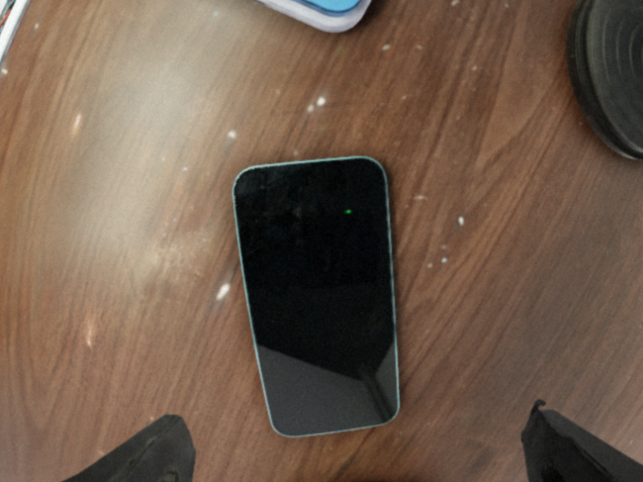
> How much depth separates the spot at (x=309, y=93) from the spot at (x=142, y=349), in mm?
28mm more distance.
> distance camera the spot at (x=213, y=129)
Give it in mm.
Depth: 181mm.
> Next: the spot at (x=360, y=163) or the spot at (x=82, y=394), which is closer to the camera?
The spot at (x=360, y=163) is closest.
> Guess how far the spot at (x=576, y=284) is from the lens. Give it in mm.
Its depth is about 203mm.
